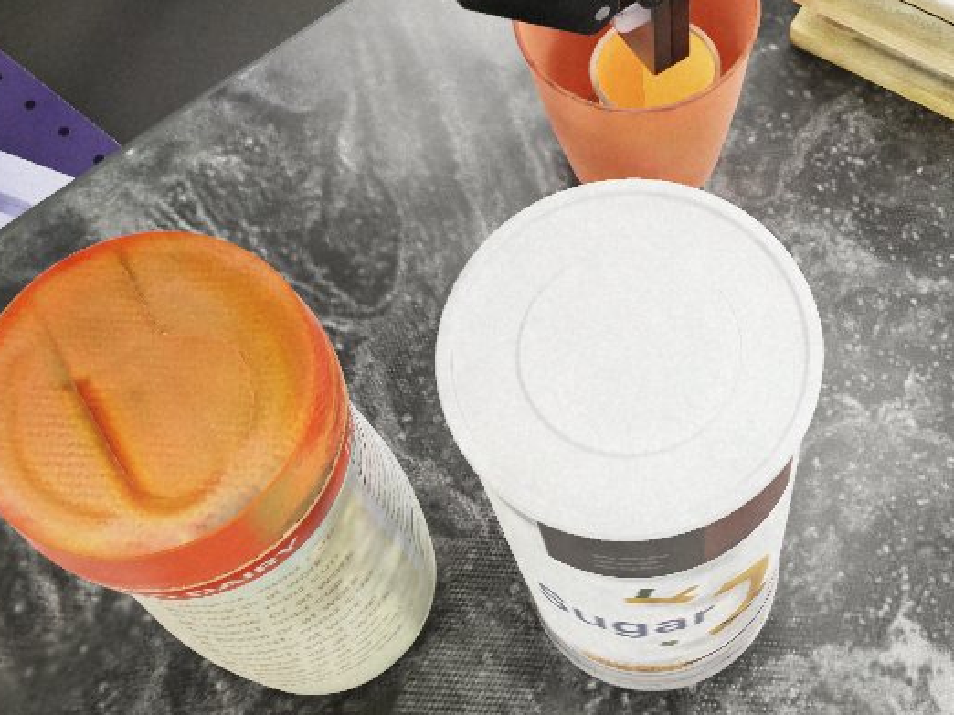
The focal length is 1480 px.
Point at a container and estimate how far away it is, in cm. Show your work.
Position in the image: (238, 527)
Opposite edges: (100, 584), (334, 351)
Apparent span = √((334 − 100)² + (584 − 351)²) = 330 px
True span ≈ 6.6 cm
Depth = focal length × true span ÷ apparent span = 1480 × 6.6 ÷ 330 = 29.6 cm
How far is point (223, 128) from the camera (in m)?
0.52
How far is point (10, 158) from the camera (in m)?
0.67
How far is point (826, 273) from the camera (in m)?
0.50
